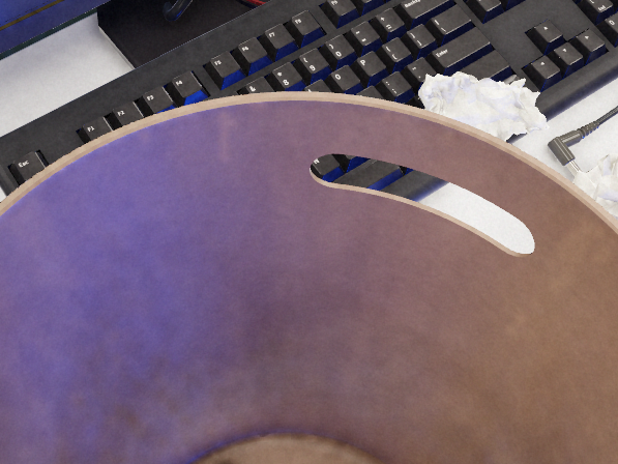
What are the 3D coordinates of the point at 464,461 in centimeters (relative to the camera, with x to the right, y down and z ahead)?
(6.4, 9.5, 38.7)

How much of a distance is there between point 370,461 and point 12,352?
0.770 ft

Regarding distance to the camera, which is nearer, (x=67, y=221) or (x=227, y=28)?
(x=67, y=221)

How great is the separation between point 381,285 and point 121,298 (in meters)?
0.091

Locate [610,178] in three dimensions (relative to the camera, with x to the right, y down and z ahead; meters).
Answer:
(0.167, -0.030, 0.517)

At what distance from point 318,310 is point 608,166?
9.36 inches

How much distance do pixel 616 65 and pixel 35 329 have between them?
1.410 feet

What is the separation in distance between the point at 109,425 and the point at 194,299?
0.066 metres

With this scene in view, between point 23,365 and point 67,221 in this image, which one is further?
point 23,365

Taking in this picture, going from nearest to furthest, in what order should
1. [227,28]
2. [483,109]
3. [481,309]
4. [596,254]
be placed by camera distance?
[596,254] < [481,309] < [483,109] < [227,28]

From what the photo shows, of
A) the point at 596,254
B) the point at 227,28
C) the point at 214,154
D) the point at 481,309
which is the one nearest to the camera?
the point at 596,254

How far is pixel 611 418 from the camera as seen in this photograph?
272 mm

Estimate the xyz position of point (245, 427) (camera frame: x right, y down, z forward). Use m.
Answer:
(-0.030, 0.094, 0.449)

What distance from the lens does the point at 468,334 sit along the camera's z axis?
1.069ft

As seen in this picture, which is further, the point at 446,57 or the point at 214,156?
the point at 446,57

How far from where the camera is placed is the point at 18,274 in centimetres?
25.4

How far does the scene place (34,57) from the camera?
0.588 meters

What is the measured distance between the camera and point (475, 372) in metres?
0.339

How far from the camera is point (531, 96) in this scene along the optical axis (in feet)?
1.666

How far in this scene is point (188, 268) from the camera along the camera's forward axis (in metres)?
0.316

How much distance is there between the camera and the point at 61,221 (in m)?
0.257

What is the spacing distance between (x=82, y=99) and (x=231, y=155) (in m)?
0.279

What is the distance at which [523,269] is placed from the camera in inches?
11.04
